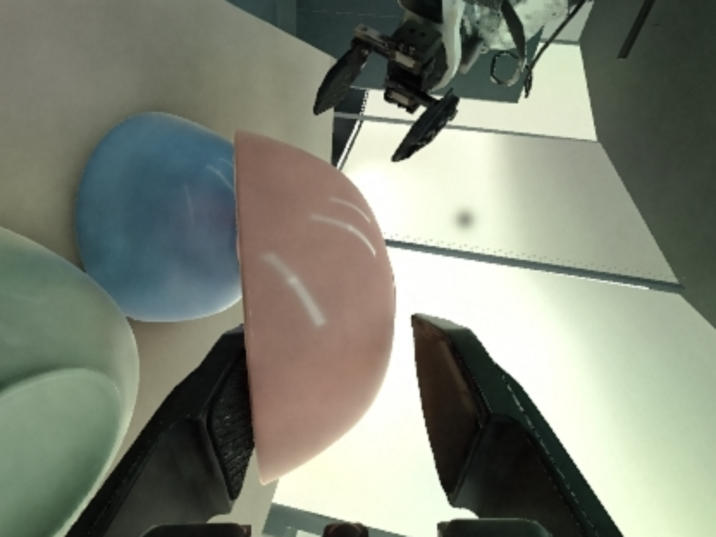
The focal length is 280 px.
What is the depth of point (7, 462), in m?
0.072
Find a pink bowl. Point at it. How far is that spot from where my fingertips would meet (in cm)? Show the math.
Where the fingertips would meet: at (342, 323), depth ~ 10.4 cm
Pink bowl: at (333, 245), depth ~ 7.5 cm
Ahead = object depth - fingertip depth = 7.5 - 10.4 = -2.9 cm
Right of the fingertips ~ -0.2 cm
Down from the fingertips ~ -2.5 cm
Distance = sqrt(ahead**2 + right**2 + down**2) = sqrt((-2.9)**2 + (-0.2)**2 + (-2.5)**2) = 3.8 cm
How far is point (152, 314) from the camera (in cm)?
16.3
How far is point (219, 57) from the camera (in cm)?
21.1
